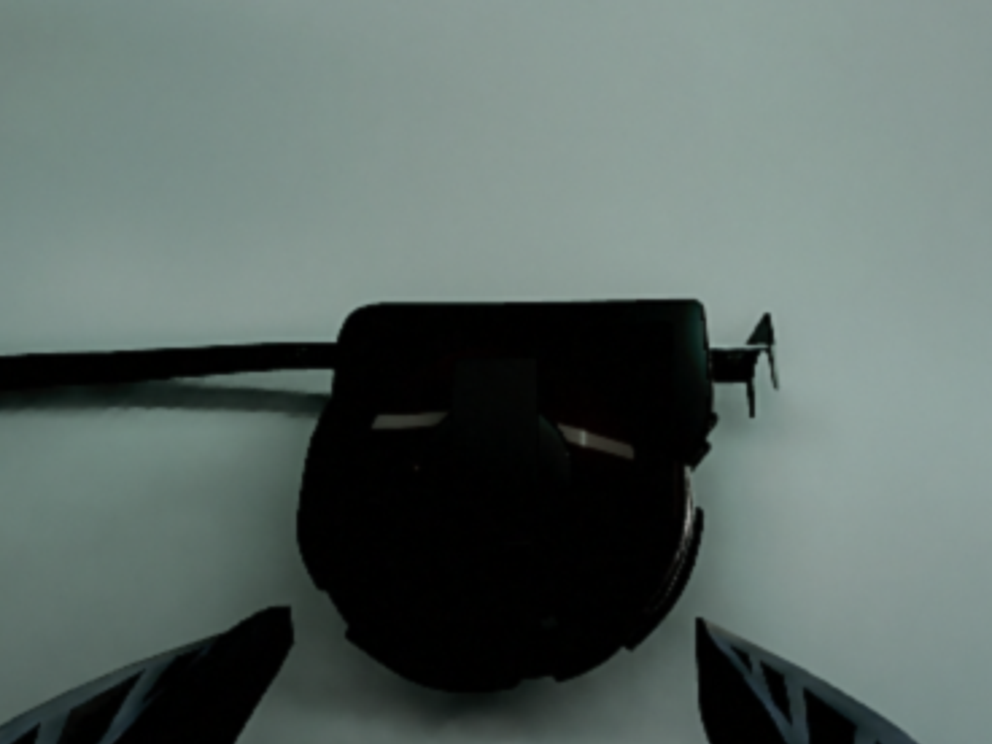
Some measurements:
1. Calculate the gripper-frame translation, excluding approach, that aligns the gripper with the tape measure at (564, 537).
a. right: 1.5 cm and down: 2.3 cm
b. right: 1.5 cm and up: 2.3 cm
b.
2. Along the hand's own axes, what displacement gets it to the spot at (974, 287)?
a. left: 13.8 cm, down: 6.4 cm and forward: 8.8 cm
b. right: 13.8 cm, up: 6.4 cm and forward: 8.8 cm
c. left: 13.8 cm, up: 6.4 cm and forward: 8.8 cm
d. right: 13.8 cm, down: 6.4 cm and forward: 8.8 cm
b.
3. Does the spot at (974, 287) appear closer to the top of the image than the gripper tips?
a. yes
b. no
a.
